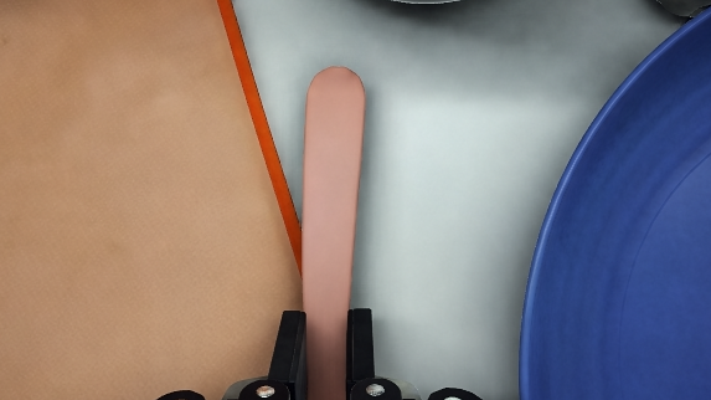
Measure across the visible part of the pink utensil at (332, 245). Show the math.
True span ≈ 1.6 cm
Opposite edges: (301, 244), (354, 247)
Span in the image = √((354 − 301)² + (247 − 244)²) = 53 px
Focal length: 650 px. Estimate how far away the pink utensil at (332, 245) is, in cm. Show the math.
Distance from the camera = focal length × true span ÷ span in the image = 650 × 1.6 ÷ 53 = 19.6 cm
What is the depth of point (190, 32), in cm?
22.1
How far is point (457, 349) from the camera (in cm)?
20.8
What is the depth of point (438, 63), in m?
0.221
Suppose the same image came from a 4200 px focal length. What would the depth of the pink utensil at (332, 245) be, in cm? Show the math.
Distance from the camera = focal length × true span ÷ span in the image = 4200 × 1.6 ÷ 53 = 126.8 cm
